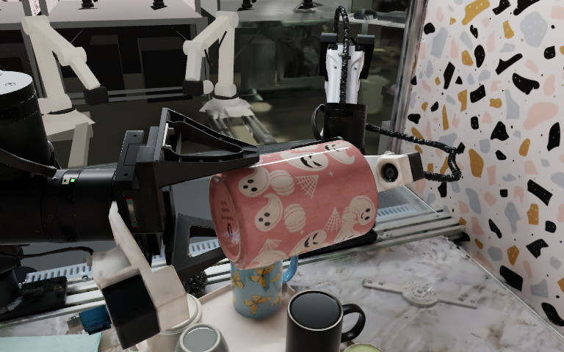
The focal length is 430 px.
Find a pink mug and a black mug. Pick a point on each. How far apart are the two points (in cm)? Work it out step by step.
Pink mug: at (245, 200), depth ≈ 30.8 cm
Black mug: at (324, 334), depth ≈ 58.3 cm
Difference across the image ≈ 21.2 cm
Depth difference = 58.3 − 30.8 = 27.5 cm
Straight-line distance = √(difference across the image² + depth difference²) = √(21.2² + 27.5²) = 34.7 cm
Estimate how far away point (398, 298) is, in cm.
77.5
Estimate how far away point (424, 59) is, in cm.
104.5
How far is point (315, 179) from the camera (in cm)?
33.1
